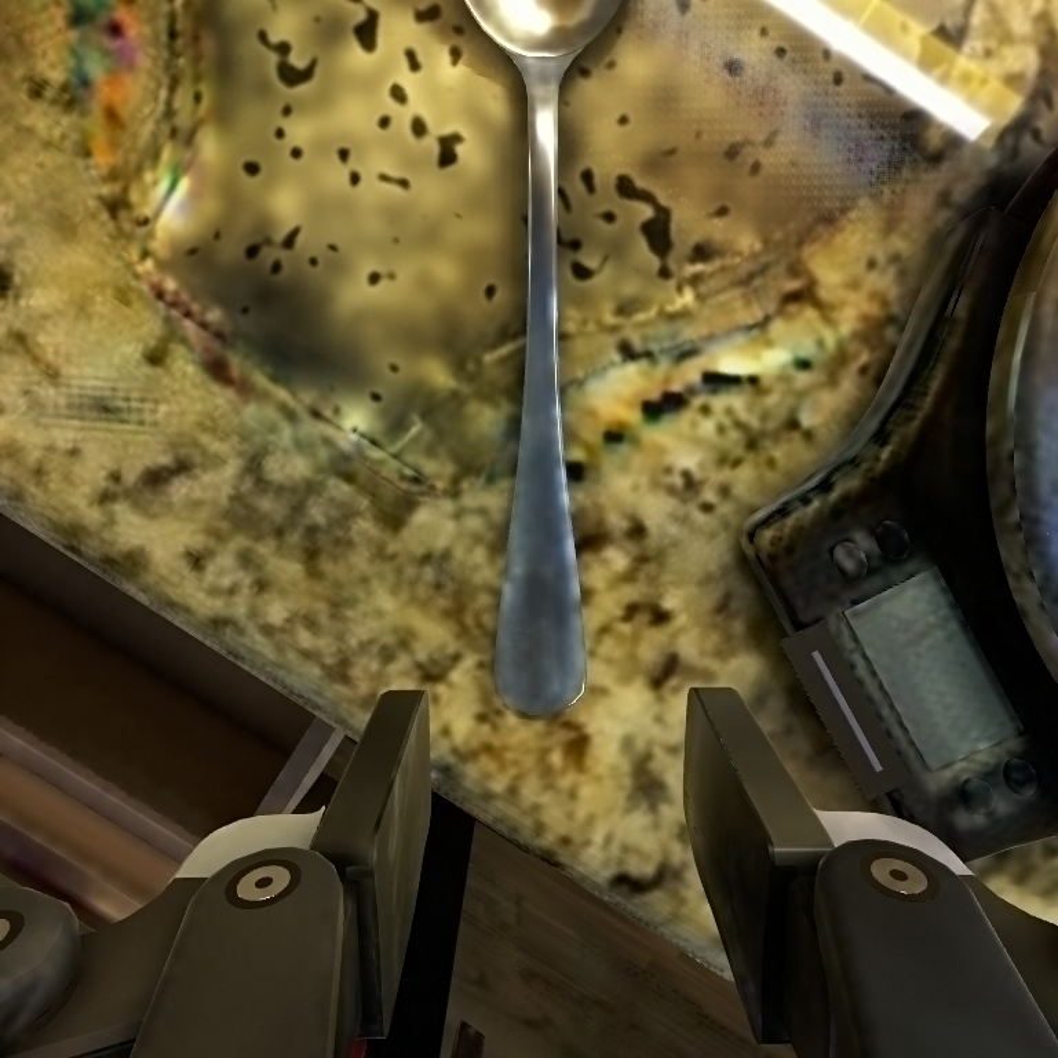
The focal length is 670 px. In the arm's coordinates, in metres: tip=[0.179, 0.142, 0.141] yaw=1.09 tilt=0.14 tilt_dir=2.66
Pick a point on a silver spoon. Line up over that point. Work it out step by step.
Silver spoon: pixel (542, 47)
Going straight down, the gripper lands at: (547, 669)
Error right in the picture ≈ -0.001 m
Error up in the picture ≈ 0.135 m
Picture right, in the arm's axes = (cos(yaw), sin(yaw)) = (cos(1.09), sin(1.09)) = (0.462, 0.887)
Picture up, in the arm's axes = (-sin(yaw), cos(yaw)) = (-0.887, 0.462)
Move = error right * picture right + error up * picture up = -0.001 * (0.462, 0.887) + 0.135 * (-0.887, 0.462) = (-0.120, 0.061) m
New position = tip + move = (0.179, 0.142) + (-0.120, 0.061) = (0.059, 0.203) m
Length of the move = sqrt((-0.120)^2 + 0.061^2) = 0.135 m
Lined up before moving (within 0.02 m)? 0.135 >= 0.02, so no
